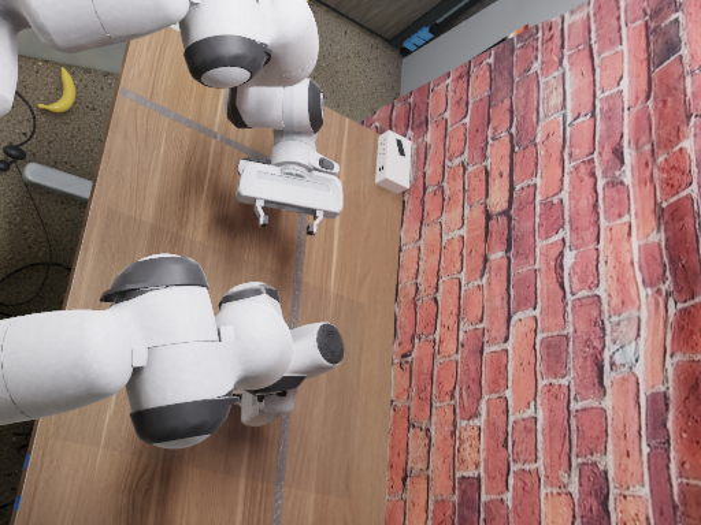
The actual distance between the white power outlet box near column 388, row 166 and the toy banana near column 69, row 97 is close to 1.16 m.
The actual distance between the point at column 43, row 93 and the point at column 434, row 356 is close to 1.56 m.
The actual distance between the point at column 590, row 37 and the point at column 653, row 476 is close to 0.92 m.
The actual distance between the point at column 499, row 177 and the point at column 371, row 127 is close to 0.58 m.
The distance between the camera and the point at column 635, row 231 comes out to 1.43 m.
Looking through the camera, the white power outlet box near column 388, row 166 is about 1.94 m away.
